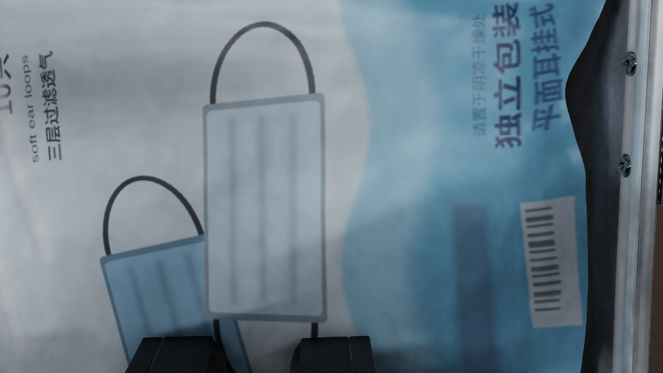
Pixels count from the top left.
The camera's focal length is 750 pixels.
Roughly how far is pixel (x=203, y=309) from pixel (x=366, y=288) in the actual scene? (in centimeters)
4
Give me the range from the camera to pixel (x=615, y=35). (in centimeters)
16
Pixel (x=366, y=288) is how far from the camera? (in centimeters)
16
